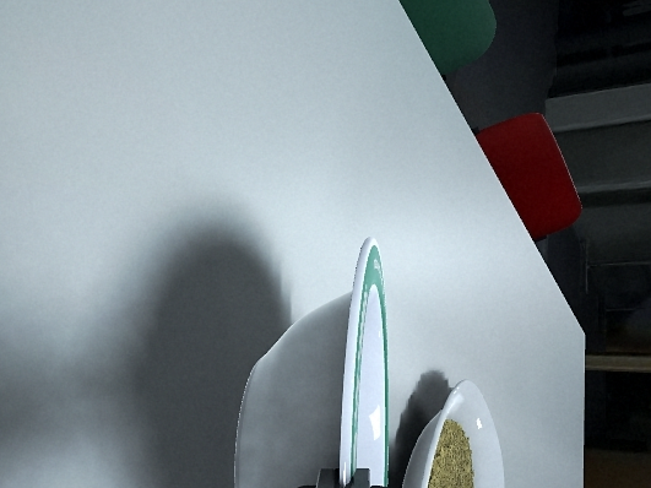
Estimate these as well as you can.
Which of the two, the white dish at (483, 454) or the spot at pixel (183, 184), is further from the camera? the white dish at (483, 454)
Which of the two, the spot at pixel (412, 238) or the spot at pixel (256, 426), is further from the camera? the spot at pixel (412, 238)
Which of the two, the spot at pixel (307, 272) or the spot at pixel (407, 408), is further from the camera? the spot at pixel (407, 408)
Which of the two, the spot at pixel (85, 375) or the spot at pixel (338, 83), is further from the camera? the spot at pixel (338, 83)
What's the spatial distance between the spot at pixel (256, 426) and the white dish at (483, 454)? approximately 46.0cm
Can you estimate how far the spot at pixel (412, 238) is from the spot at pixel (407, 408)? approximately 14.8cm
